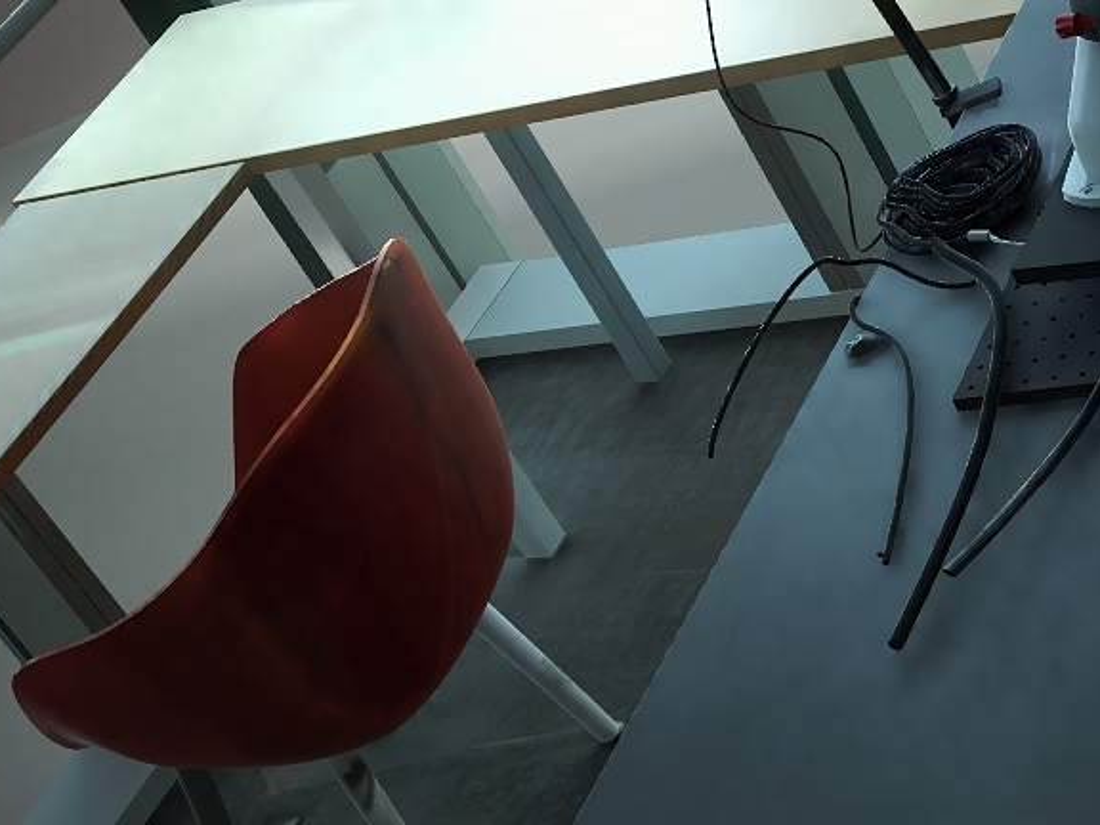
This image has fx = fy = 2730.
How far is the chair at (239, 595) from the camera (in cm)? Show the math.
True size ≈ 60.3 cm
Opposite edges: (11, 688), (513, 484)
Size in the image = √((513 − 11)² + (688 − 484)²) = 542 px
Depth = focal length × true size ÷ size in the image = 2730 × 60.3 ÷ 542 = 303.7 cm
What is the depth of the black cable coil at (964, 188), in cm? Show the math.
True size ≈ 15.5 cm
Opposite edges: (884, 229), (1040, 151)
Size in the image = √((1040 − 884)² + (229 − 151)²) = 174 px
Depth = focal length × true size ÷ size in the image = 2730 × 15.5 ÷ 174 = 243.2 cm
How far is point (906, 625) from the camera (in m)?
2.02
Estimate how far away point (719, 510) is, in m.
3.77
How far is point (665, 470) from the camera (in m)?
3.92
